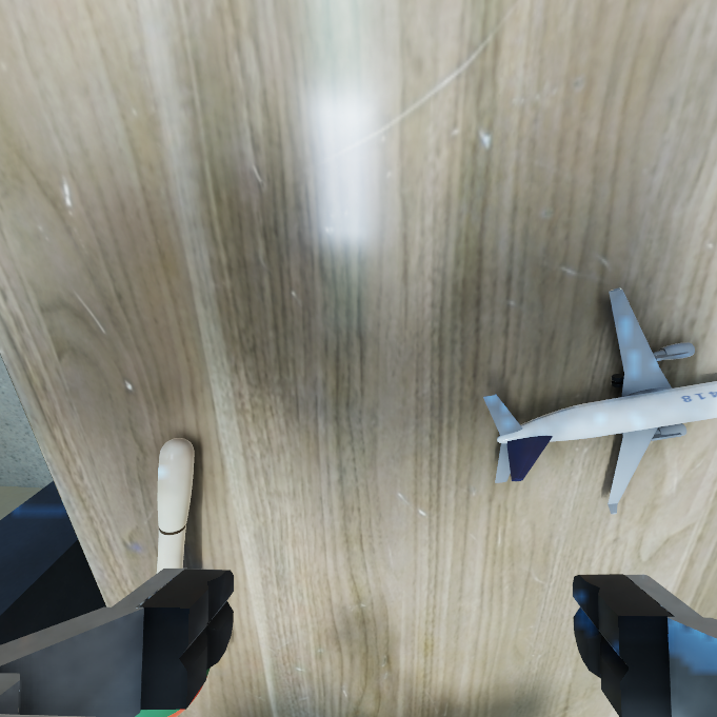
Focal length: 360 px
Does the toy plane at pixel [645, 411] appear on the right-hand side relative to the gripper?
yes
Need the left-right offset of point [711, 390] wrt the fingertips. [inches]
5.5 to the right
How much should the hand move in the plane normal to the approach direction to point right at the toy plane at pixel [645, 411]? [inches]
4.3 to the right, then 1.5 up
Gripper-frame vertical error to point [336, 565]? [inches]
2.7 down
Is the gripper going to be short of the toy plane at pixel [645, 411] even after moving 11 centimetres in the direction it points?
no
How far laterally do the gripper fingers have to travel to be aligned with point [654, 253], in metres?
0.112 to the right
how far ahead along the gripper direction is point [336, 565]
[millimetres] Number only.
159
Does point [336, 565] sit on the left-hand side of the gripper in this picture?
yes
